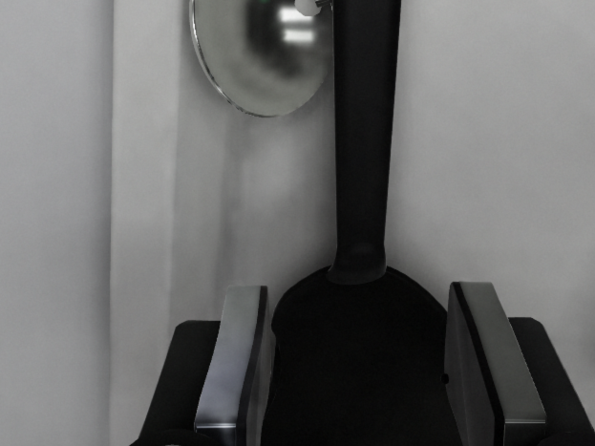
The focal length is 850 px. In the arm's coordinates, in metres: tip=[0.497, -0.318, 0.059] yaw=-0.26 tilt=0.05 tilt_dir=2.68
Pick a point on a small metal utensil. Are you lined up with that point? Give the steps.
Small metal utensil: pixel (247, 12)
Going straight down, the gripper lands at: (359, 231)
Offset right in the picture ≈ -0.024 m
Offset up in the picture ≈ 0.040 m
Picture right, in the arm's axes = (cos(yaw), sin(yaw)) = (cos(-0.26), sin(-0.26)) = (0.966, -0.257)
Picture up, in the arm's axes = (-sin(yaw), cos(yaw)) = (0.257, 0.966)
Move = offset right · picture right + offset up · picture up = -0.024 · (0.966, -0.257) + 0.040 · (0.257, 0.966) = (-0.013, 0.045) m
New position = tip + move = (0.497, -0.318) + (-0.013, 0.045) = (0.484, -0.273) m
Distance to move = √((-0.013)² + 0.045²) = 0.047 m
Lined up (within 0.02 m)? 0.047 ≥ 0.02, so no
